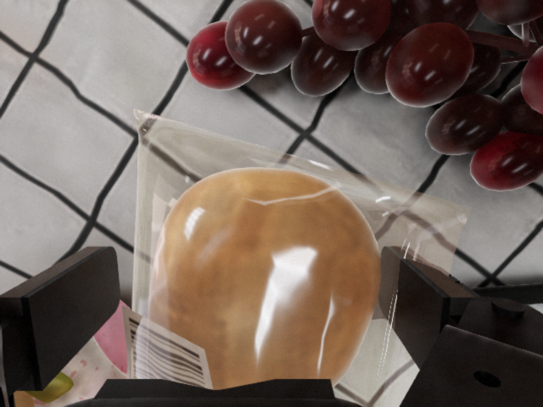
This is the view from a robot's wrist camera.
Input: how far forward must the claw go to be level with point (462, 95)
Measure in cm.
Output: 0.5 centimetres
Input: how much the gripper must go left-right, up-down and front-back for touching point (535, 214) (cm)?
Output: right: 11.0 centimetres; up: 1.5 centimetres; forward: 1.7 centimetres
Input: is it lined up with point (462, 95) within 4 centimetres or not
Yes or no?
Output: no
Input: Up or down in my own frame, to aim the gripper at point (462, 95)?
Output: up
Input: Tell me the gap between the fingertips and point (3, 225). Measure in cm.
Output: 10.1 centimetres
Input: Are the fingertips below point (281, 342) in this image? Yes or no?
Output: no
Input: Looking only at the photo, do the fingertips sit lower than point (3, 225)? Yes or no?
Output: yes
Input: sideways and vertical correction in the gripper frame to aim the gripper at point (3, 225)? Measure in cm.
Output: left: 9.9 centimetres; up: 1.0 centimetres
